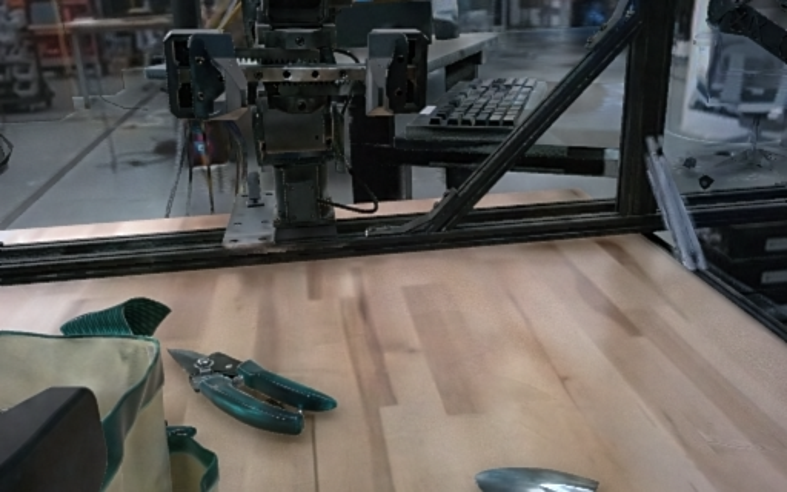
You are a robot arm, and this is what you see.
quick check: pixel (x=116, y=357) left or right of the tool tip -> Left
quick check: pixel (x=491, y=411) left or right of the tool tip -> Right
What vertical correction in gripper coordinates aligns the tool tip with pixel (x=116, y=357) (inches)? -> Down: 4.4 inches
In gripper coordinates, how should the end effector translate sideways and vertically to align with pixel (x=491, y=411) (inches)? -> Right: 2.2 inches, down: 9.7 inches
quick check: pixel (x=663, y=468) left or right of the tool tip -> Right
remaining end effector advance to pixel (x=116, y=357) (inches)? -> 7.5 inches
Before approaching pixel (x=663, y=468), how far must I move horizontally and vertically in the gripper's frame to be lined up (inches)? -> Right: 5.9 inches, down: 9.4 inches
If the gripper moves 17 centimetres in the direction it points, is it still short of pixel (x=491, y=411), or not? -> Yes
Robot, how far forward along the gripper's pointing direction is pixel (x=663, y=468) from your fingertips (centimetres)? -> 27.1 centimetres
